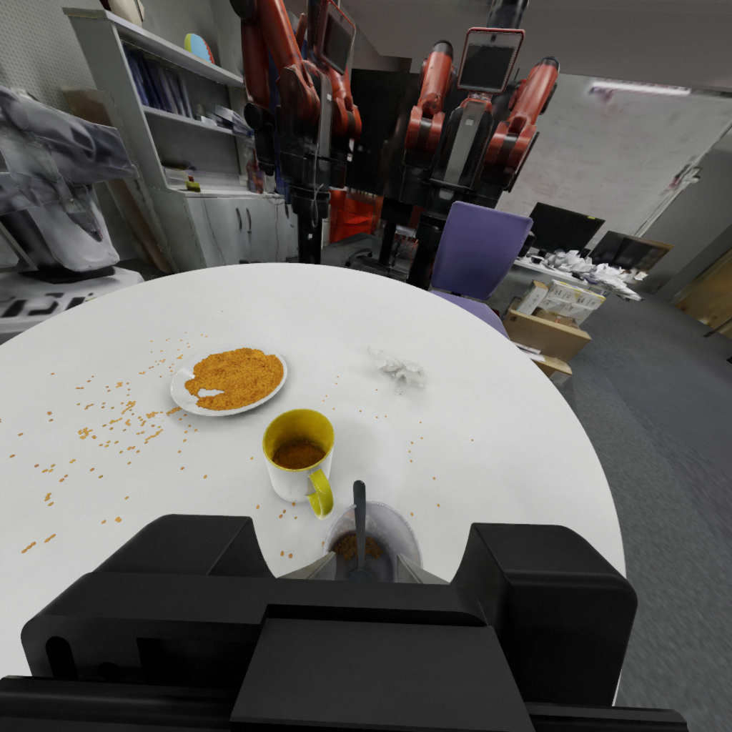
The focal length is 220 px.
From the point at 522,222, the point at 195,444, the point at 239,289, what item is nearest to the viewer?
the point at 195,444

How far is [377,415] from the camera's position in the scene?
0.419 m

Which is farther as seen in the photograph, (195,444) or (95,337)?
(95,337)

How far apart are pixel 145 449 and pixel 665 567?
1.933 m

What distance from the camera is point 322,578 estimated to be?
0.308 ft

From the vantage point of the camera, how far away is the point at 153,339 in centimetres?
47.1

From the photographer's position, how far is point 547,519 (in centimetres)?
32.8

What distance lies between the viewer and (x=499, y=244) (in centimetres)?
130.4

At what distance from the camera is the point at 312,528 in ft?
0.901

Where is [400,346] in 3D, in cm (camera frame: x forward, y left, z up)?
(60.4, -9.6, 5.4)

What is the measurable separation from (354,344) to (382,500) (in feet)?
1.197

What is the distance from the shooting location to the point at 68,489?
265 millimetres

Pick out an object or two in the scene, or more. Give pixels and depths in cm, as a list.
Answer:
- crumpled white sheet (402,368): 49.1 cm
- spoon (359,487): 20.7 cm
- purple chair (465,241): 133.5 cm
- white cup (290,455): 30.2 cm

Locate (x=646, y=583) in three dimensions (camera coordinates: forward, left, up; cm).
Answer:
(91.1, -116.9, -90.7)

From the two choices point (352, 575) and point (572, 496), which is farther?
point (572, 496)

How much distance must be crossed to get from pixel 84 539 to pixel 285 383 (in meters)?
0.291

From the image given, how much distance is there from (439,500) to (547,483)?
205 mm

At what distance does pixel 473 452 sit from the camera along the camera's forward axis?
393 millimetres
